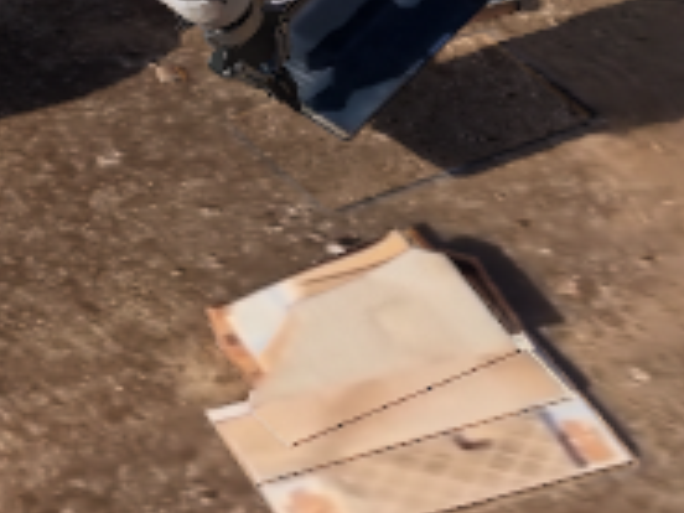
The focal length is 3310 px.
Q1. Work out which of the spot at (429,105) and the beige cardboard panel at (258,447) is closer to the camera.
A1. The beige cardboard panel at (258,447)

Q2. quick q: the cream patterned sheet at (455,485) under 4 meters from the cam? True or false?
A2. True

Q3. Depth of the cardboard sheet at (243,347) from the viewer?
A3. 3.12 meters

